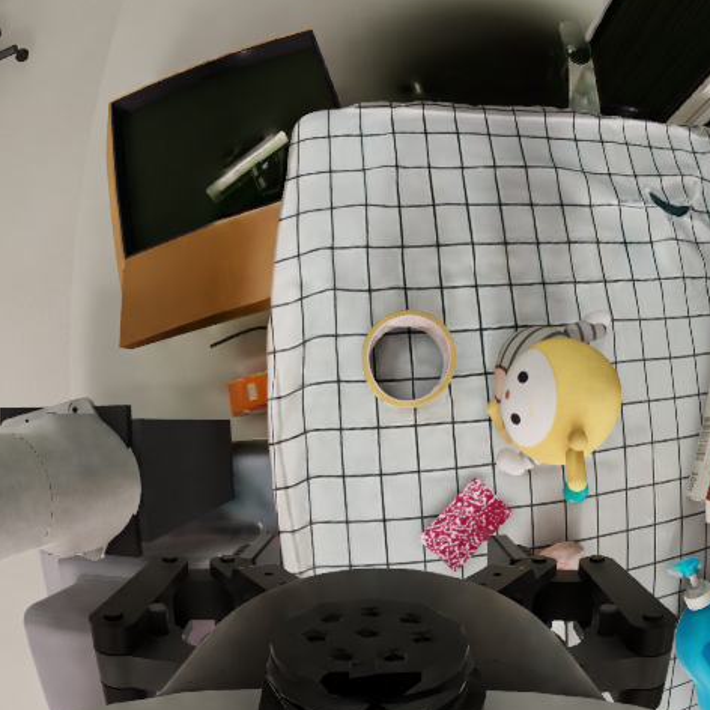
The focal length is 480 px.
**Camera distance of the yellow plush toy located at 566,379?**
approximately 13.1 inches

**Is the yellow tape roll located at 436,327 in excess of 8 inches from the lens? Reply YES or NO.**
YES

**Estimate how far from the lens the surface at 26,313 is.**
approximately 47.9 inches

**Depth comparison between the surface at 72,549 and the surface at 77,157: which is farther?**
the surface at 77,157

**Is it the case that the surface at 29,382 lies farther from the camera than the surface at 391,570? Reply YES or NO.**
YES

**What's the z-distance of the surface at 507,436 from the camera?**
approximately 17.5 inches

**Is the surface at 688,59 less than 10 inches out from the lens? Reply YES or NO.**
NO

**Give me the direct distance from the yellow plush toy located at 566,379 to the yellow tape roll located at 436,327.**
approximately 5.5 inches

